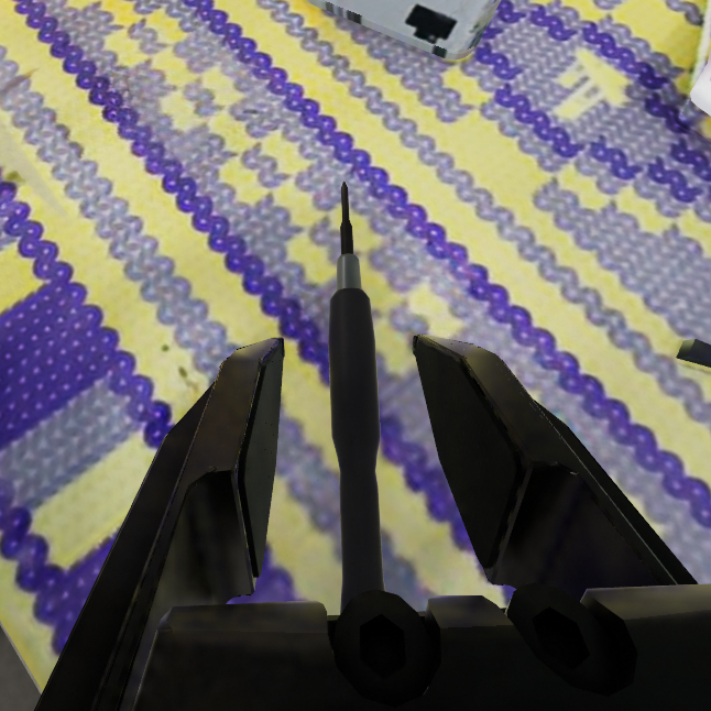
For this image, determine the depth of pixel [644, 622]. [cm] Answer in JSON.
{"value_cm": 2.4}
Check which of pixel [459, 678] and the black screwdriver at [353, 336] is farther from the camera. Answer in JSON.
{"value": "black screwdriver at [353, 336]"}
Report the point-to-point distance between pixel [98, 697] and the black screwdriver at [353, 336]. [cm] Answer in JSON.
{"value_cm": 8.2}
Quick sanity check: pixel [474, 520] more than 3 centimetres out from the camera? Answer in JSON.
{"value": true}
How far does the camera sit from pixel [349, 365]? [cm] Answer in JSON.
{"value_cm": 10.3}
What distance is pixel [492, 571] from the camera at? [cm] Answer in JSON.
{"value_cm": 6.9}
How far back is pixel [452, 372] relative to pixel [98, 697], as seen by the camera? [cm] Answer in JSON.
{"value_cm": 4.4}
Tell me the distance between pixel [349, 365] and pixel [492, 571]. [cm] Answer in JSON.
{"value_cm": 5.3}
